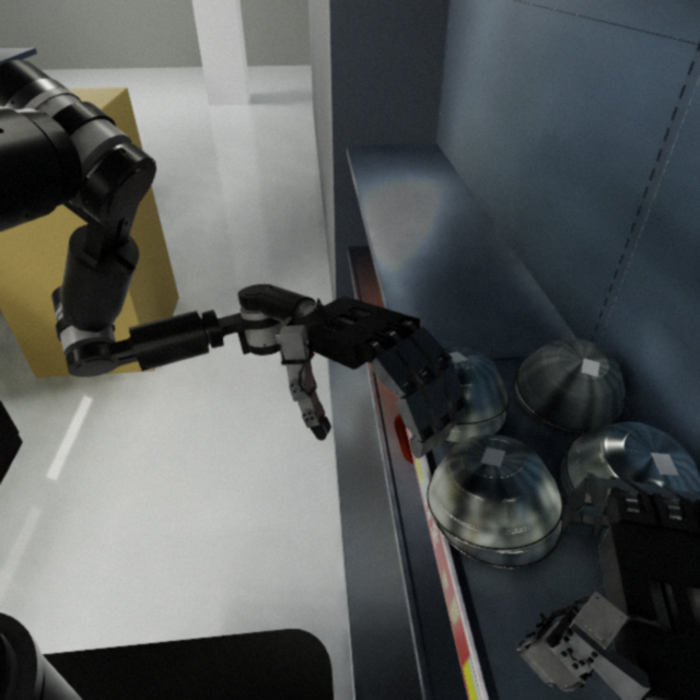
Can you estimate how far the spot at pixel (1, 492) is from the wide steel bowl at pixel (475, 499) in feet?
5.8 feet.

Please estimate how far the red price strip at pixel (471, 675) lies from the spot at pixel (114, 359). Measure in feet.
2.1 feet.

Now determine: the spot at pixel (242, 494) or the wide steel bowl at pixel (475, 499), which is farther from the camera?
The spot at pixel (242, 494).

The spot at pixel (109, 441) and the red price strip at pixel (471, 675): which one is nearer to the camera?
The red price strip at pixel (471, 675).

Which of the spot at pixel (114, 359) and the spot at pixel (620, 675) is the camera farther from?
The spot at pixel (114, 359).

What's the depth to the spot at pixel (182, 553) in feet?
5.1 feet.

